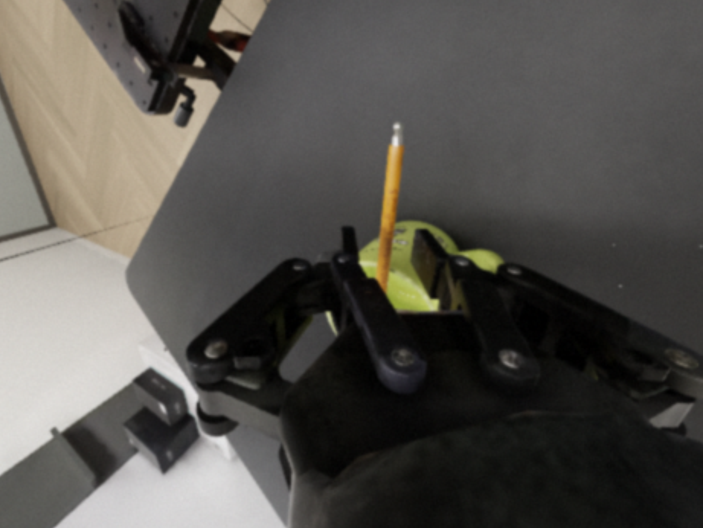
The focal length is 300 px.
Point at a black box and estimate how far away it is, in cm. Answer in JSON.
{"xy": [157, 440], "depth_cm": 97.1}
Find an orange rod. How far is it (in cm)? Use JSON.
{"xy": [386, 220], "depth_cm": 17.0}
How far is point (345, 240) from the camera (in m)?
0.148
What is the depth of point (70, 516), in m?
0.883
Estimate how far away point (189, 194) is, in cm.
43.6
